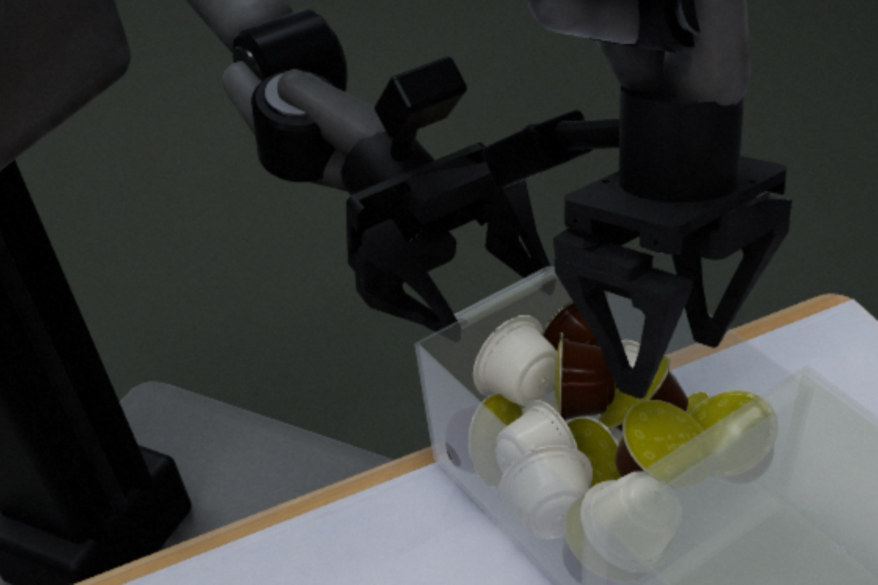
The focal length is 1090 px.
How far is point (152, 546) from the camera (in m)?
1.11
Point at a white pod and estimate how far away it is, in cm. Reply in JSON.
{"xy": [530, 377], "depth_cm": 63.8}
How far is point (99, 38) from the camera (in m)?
0.69
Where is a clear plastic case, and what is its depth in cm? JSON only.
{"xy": [742, 549], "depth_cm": 50.2}
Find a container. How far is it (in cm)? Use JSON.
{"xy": [557, 513], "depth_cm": 56.4}
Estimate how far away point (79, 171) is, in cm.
193.6
